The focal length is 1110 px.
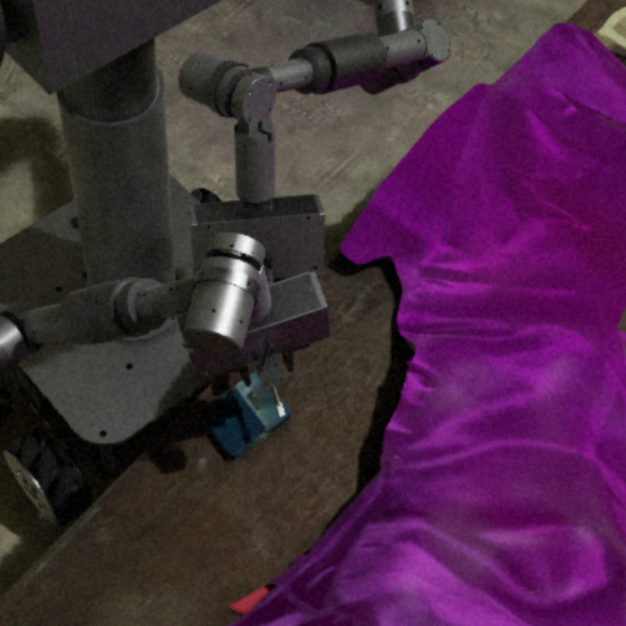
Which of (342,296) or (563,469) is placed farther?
(342,296)

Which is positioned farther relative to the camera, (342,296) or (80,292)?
(342,296)

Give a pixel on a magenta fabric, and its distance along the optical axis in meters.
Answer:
(525,205), 1.565 meters

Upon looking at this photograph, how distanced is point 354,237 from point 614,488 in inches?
18.36

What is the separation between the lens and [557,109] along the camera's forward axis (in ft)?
5.49

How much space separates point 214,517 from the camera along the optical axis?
1.30m

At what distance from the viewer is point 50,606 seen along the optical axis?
4.029 feet

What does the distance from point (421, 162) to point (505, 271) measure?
206mm

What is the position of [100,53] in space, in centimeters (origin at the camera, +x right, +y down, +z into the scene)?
(-27.1, -33.1, 141.1)

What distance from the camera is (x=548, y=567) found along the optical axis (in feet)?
4.03

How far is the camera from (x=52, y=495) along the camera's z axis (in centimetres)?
204.2

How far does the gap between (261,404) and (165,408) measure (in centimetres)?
61.2

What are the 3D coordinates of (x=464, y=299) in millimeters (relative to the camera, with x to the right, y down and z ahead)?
(198, -18, 1475)

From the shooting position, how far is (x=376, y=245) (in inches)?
59.05

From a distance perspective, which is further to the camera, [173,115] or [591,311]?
[173,115]

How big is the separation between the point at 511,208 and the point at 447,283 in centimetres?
16.2

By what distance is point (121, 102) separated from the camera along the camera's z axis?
1.55m

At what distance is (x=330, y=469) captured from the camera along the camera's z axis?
4.417ft
